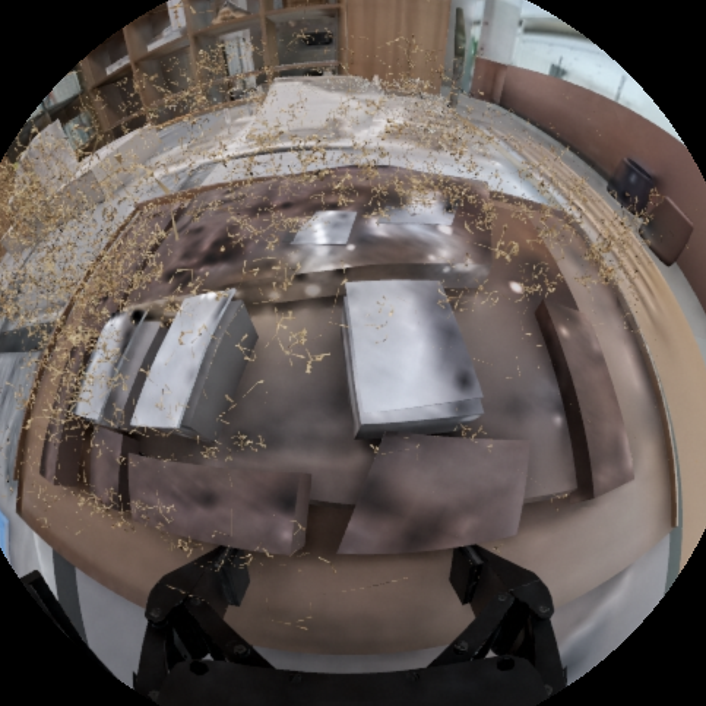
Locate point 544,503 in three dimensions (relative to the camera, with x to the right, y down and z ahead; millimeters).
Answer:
(120, 93, 123)

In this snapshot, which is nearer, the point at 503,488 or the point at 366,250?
the point at 503,488

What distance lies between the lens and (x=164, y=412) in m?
0.10

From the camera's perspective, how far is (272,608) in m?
0.10

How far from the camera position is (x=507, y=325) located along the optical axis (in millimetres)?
166

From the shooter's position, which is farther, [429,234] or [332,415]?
[429,234]

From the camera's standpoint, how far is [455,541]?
0.301 ft

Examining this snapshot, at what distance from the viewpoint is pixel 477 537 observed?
0.09 meters

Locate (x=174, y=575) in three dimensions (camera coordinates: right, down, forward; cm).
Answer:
(-6.3, 7.9, 5.9)

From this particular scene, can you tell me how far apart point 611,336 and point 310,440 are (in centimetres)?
28.7

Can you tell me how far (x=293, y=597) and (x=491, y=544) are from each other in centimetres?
11.3

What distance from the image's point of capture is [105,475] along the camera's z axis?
0.330ft

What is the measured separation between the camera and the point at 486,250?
0.17 metres

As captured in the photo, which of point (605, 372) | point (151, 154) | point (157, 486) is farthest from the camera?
point (151, 154)

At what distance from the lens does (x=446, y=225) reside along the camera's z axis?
0.18 meters

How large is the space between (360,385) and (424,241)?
4.39 inches

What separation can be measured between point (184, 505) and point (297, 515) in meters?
0.05
